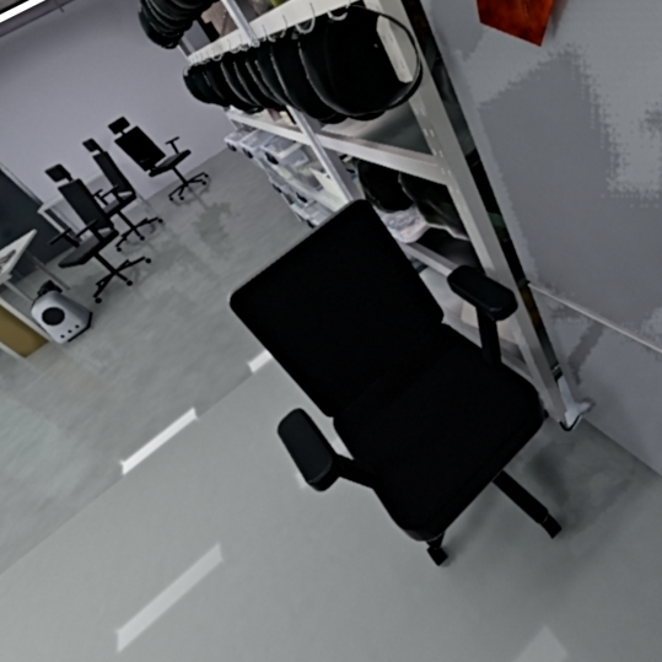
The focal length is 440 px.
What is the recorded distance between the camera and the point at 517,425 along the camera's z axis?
1.058m

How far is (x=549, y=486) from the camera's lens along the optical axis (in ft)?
4.586

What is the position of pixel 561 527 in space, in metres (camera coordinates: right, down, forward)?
(0.704, 0.552, 1.316)

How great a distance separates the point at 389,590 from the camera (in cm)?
151.8

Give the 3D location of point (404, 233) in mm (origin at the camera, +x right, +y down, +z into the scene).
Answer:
(299, -376, 1561)

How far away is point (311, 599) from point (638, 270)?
1468 mm

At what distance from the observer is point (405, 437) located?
1.214 metres

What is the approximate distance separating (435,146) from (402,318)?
1.670 ft

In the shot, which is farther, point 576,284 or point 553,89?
point 576,284

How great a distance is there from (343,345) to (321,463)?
1.139ft

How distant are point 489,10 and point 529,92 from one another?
16.5 centimetres

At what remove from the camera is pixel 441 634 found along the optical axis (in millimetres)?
1361

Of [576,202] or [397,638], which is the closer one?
[576,202]

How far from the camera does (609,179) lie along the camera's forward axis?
586mm

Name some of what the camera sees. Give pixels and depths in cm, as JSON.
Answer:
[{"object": "swivel chair", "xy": [356, 279], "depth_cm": 117.5}]

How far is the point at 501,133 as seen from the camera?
732mm

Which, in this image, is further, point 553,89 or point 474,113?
point 474,113

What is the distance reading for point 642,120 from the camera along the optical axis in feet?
1.534
